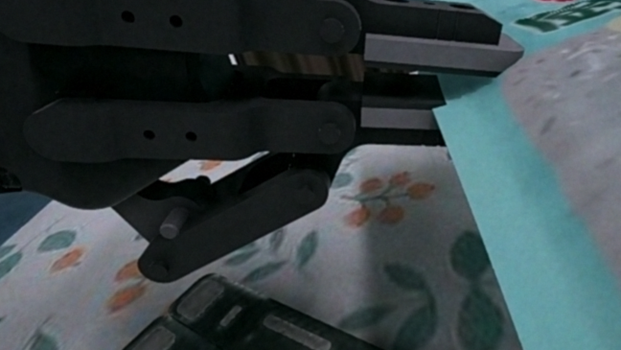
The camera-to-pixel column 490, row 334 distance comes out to 18.1 cm.
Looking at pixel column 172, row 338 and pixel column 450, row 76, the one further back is pixel column 172, row 338.
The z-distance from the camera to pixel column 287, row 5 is 8.1 cm.
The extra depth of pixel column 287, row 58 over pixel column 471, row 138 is 64.8 cm.
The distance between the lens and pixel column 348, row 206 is 29.7 cm.
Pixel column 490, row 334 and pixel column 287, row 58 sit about 62.1 cm from each other.
